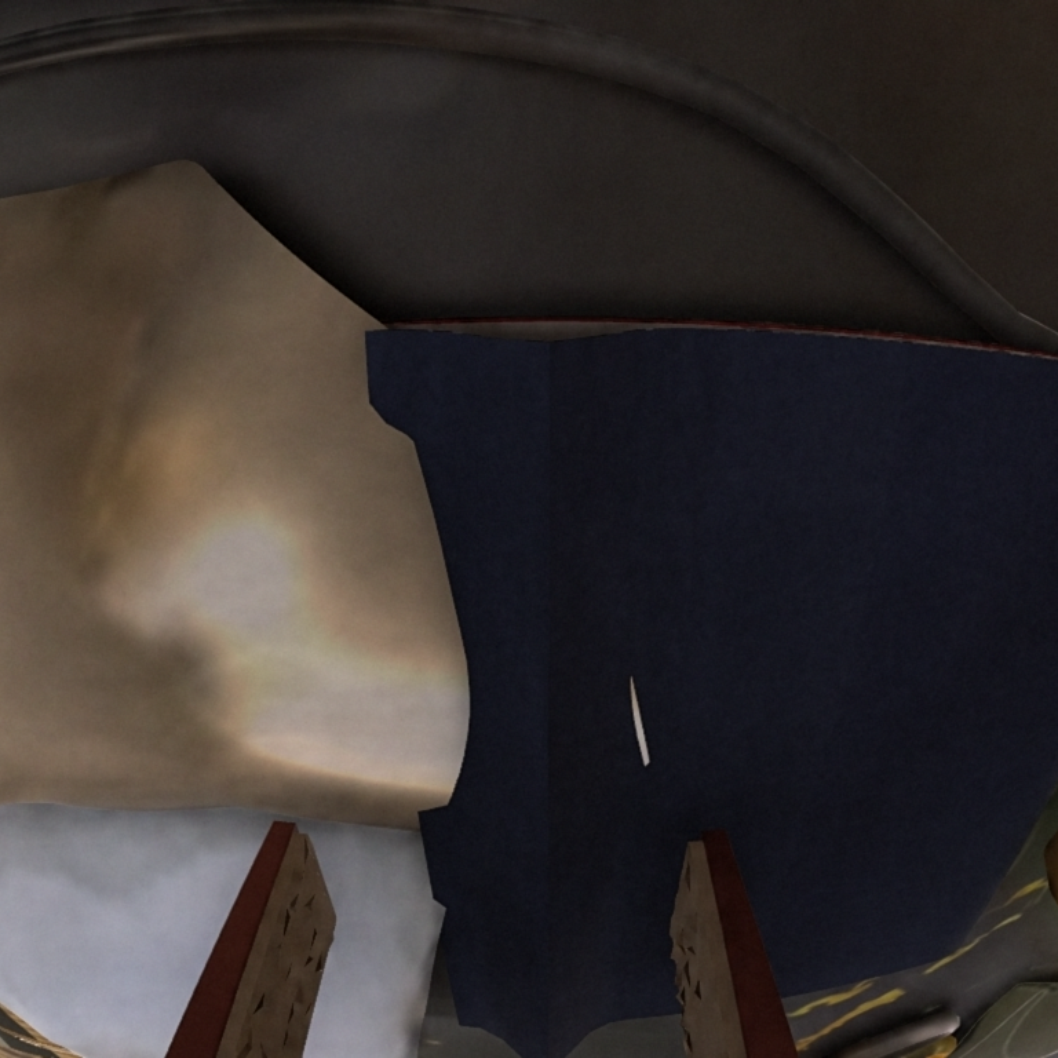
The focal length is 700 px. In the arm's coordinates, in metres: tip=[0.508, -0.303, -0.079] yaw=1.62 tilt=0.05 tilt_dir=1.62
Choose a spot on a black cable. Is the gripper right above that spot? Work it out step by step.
Black cable: pixel (216, 24)
Going straight down, the gripper lands at: (498, 853)
Error right in the image: about -0.033 m
Error up in the image: about 0.118 m
Image right, in the arm's axes = (cos(yaw), sin(yaw)) = (cos(1.62), sin(1.62)) = (-0.049, 0.999)
Image up, in the arm's axes = (-sin(yaw), cos(yaw)) = (-0.999, -0.049)
Move = error right * image right + error up * image up = -0.033 * (-0.049, 0.999) + 0.118 * (-0.999, -0.049) = (-0.116, -0.039) m
New position = tip + move = (0.508, -0.303) + (-0.116, -0.039) = (0.392, -0.342) m
Distance to move = sqrt((-0.116)^2 + (-0.039)^2) = 0.122 m
Lined up (within 0.02 m)? 0.122 >= 0.02, so no
